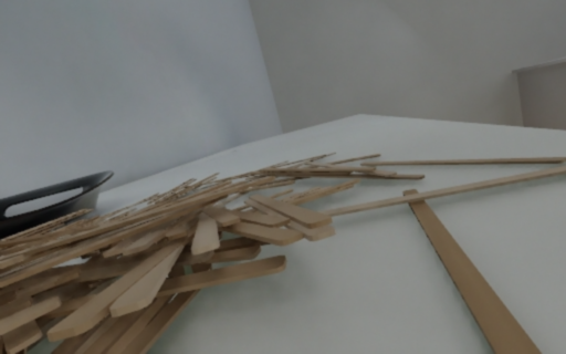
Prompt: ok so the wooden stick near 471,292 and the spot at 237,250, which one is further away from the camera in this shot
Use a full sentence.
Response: Between the spot at 237,250 and the wooden stick near 471,292, the one that lies farther from the camera is the spot at 237,250.

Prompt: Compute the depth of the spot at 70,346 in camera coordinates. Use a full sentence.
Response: The range from the camera to the spot at 70,346 is 6.7 centimeters.

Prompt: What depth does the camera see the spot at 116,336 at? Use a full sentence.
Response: The distance between the camera and the spot at 116,336 comes out to 6.7 centimeters.

